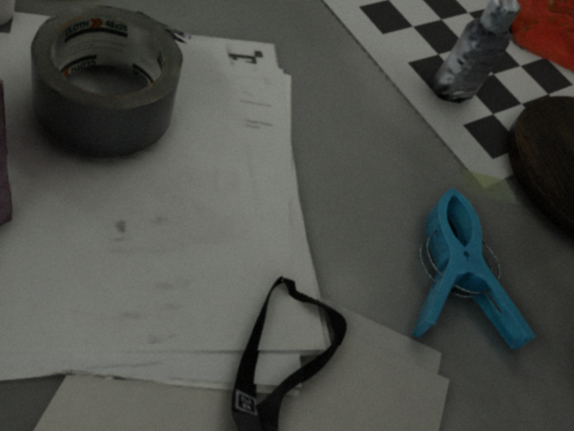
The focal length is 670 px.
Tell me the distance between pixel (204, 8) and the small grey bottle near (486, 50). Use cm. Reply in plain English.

Roughly 24.6 cm.

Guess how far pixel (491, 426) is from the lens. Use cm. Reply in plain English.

It's roughly 43.6 cm from the lens.

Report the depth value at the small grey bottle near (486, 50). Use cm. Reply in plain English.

55.7 cm from the camera.

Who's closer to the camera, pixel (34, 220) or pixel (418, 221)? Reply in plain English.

Pixel (34, 220), I think.

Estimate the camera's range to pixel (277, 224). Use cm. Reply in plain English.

I'd estimate 47.1 cm.

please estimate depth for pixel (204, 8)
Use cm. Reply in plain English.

Depth: 58.6 cm.

